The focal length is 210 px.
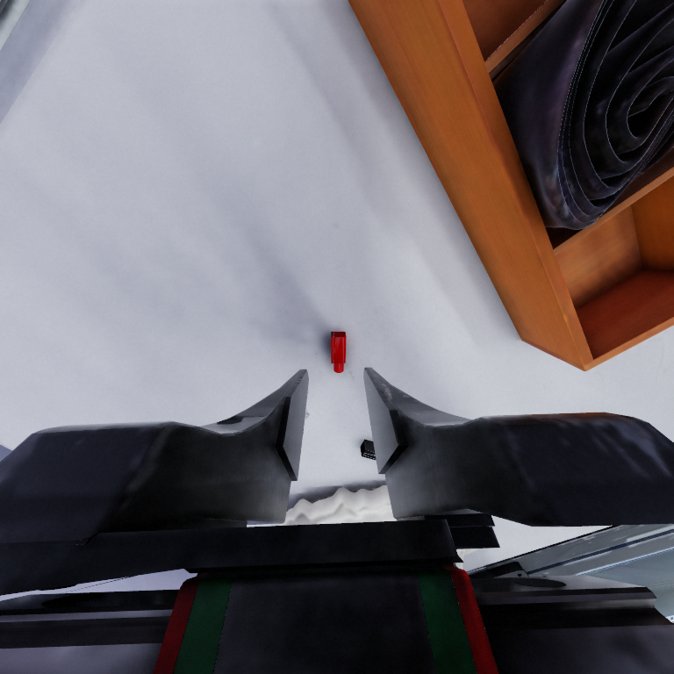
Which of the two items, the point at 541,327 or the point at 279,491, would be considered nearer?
the point at 279,491

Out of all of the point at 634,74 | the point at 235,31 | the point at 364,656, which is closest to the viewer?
the point at 364,656

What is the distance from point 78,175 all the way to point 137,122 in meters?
0.051

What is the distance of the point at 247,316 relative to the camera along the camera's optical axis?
163mm

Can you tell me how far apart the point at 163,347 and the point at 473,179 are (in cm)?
24.3

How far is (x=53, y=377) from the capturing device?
0.594ft

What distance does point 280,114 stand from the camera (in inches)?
4.61

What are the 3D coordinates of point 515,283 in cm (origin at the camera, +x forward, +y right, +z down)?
(13.4, 11.6, -3.5)

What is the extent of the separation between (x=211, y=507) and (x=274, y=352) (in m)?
0.140

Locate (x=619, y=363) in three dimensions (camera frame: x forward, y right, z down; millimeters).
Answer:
(191, 261, 25)

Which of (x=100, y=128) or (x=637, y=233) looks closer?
(x=100, y=128)

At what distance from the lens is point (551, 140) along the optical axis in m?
0.072

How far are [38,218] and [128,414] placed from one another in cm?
16.6

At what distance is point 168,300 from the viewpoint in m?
0.157

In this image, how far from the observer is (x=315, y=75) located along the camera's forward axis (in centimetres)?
11.1

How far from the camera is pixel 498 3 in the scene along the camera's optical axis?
98 mm

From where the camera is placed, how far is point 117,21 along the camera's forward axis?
10.2 cm
